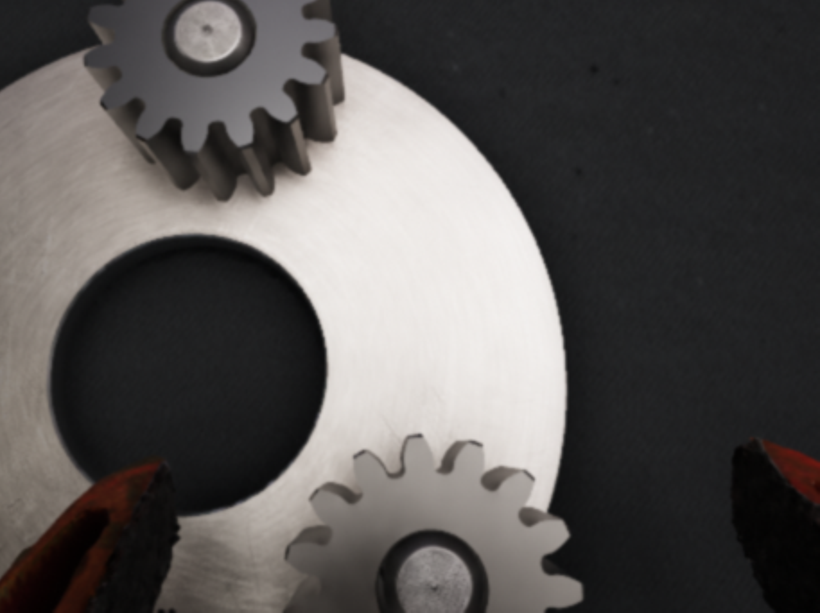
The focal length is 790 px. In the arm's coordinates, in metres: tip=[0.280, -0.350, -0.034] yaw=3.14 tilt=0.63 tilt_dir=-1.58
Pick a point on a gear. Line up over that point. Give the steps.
Gear: pixel (142, 77)
Where the gripper would land: (439, 508)
Error right in the image ≈ -0.046 m
Error up in the image ≈ 0.068 m
Image right, in the arm's axes = (cos(yaw), sin(yaw)) = (cos(3.14), sin(3.14)) = (-1.000, 0.002)
Image up, in the arm's axes = (-sin(yaw), cos(yaw)) = (-0.002, -1.000)
Move = error right · image right + error up · image up = -0.046 · (-1.000, 0.002) + 0.068 · (-0.002, -1.000) = (0.046, -0.068) m
Goal = tip + move = (0.280, -0.350) + (0.046, -0.068) = (0.326, -0.418) m
Distance to move = √(0.046² + (-0.068)²) = 0.082 m
Already lined up (within 0.02 m)? 0.082 ≥ 0.02, so no
